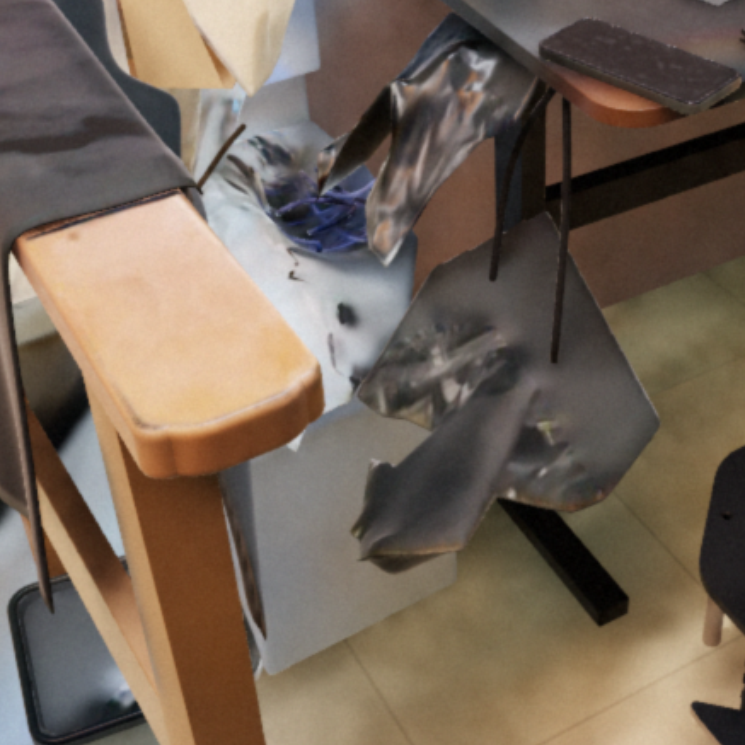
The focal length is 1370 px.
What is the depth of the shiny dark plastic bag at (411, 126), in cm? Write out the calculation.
Physical span ≈ 10.1 cm
Edges: (377, 95), (456, 168)
Apparent span = √((456 − 377)² + (168 − 95)²) = 108 px
Depth = focal length × physical span / apparent span = 1370 × 10.1 / 108 = 128.1 cm
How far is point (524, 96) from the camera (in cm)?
123.5
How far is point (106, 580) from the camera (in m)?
0.864
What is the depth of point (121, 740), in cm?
120.1
